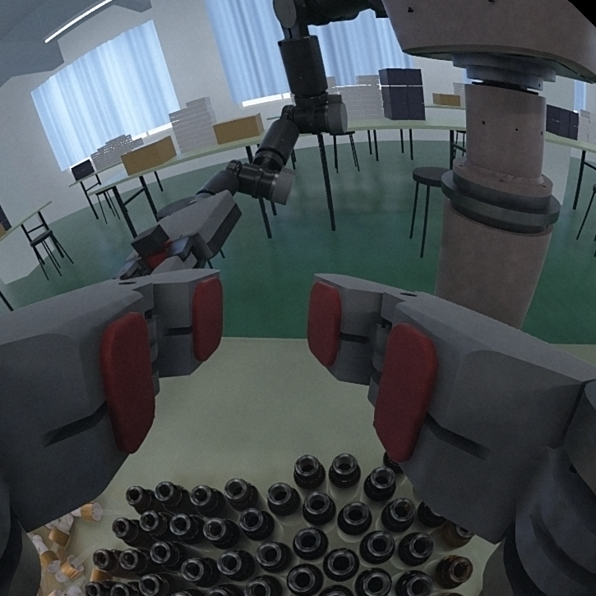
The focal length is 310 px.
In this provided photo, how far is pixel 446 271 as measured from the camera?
0.395 meters

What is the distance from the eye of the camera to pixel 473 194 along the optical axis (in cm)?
31.0

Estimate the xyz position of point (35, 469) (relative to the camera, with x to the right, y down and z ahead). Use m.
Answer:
(-0.045, 0.028, 0.034)

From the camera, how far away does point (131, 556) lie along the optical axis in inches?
5.43

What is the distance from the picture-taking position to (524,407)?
0.040 metres

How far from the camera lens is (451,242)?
14.40 inches

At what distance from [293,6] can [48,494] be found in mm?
682

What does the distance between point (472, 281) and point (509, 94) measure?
22.9 centimetres

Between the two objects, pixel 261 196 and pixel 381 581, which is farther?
pixel 261 196

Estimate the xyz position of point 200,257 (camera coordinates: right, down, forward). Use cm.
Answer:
(-11.0, -4.8, 34.4)

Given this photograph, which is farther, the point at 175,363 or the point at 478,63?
the point at 478,63

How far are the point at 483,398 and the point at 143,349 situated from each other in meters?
0.072

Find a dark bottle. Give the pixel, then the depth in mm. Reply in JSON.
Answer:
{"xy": [306, 582], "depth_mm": 128}

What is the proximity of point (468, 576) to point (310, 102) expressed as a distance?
73.3 centimetres

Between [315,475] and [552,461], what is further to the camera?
[315,475]

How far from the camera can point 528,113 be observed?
226mm

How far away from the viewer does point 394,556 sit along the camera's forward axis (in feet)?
0.487

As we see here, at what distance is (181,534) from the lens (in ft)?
0.483
